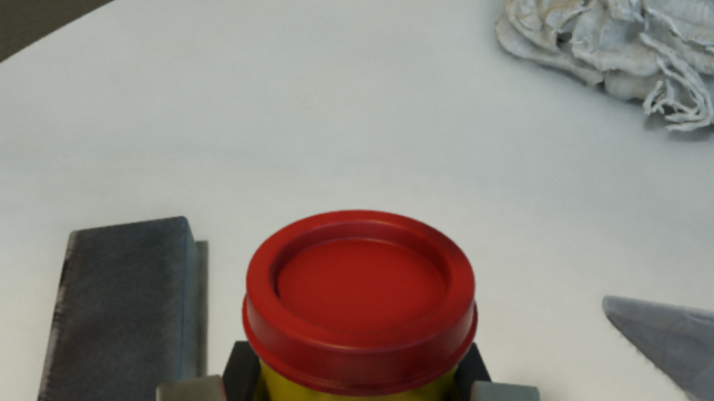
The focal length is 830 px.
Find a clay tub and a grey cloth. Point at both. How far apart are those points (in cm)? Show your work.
Clay tub: pixel (318, 311), depth: about 14.8 cm
Grey cloth: pixel (672, 27), depth: about 38.3 cm
Difference across the image: about 16.9 cm
Depth difference = 38.3 - 14.8 = 23.5 cm
Straight-line distance = sqrt(difference across the image^2 + depth difference^2) = sqrt(16.9^2 + 23.5^2) = 28.9 cm
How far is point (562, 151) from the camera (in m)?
0.400
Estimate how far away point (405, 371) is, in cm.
13.7
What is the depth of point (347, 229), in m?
0.168
